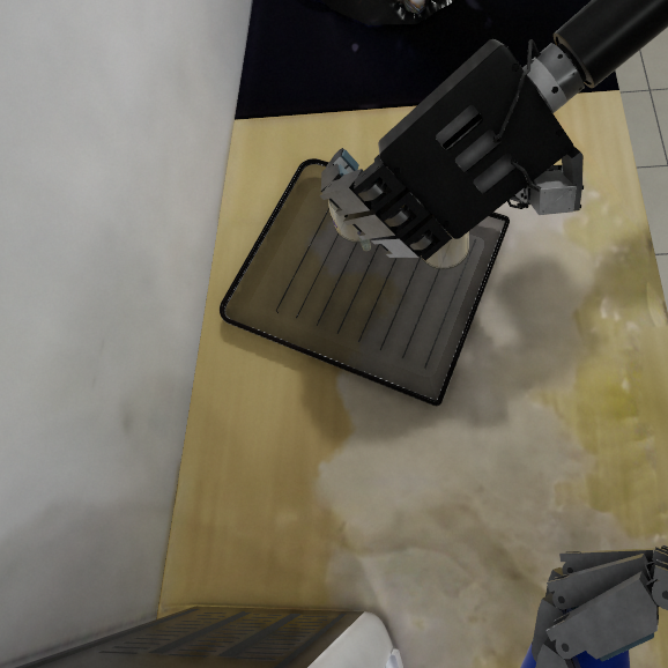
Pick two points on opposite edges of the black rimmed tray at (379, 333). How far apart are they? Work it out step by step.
True span ≈ 31.7 cm
Edges: (261, 232), (475, 312)
Span in the image = √((475 - 261)² + (312 - 232)²) = 228 px
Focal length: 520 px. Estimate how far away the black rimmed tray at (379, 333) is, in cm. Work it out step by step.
Distance = focal length · true span / span in the image = 520 · 31.7 / 228 = 72.3 cm
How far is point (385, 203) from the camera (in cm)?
41.8
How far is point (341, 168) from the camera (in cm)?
48.9
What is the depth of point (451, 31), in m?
0.87
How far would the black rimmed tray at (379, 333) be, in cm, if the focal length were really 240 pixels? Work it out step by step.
Distance = focal length · true span / span in the image = 240 · 31.7 / 228 = 33.4 cm
